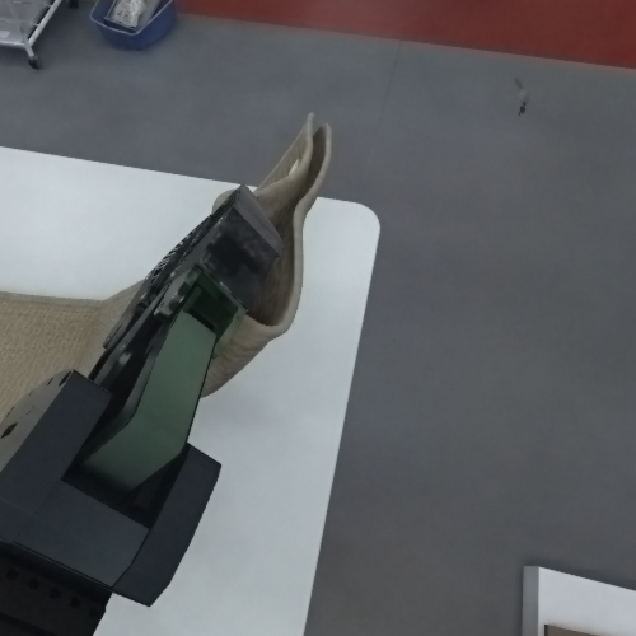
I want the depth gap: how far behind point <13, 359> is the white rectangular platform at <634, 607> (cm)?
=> It's 52.8 centimeters deeper.
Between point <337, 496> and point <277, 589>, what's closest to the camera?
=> Point <277, 589> is closer to the camera.
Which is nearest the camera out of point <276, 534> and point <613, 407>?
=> point <276, 534>
